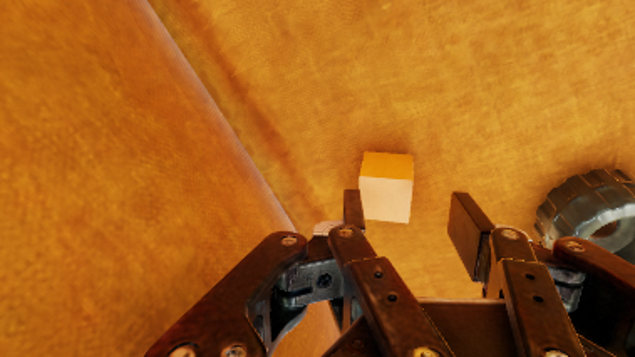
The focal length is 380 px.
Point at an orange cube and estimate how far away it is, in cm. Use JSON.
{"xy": [382, 171], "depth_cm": 18.1}
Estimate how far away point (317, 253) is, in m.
0.121
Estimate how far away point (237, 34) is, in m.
0.182
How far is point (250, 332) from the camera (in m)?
0.080
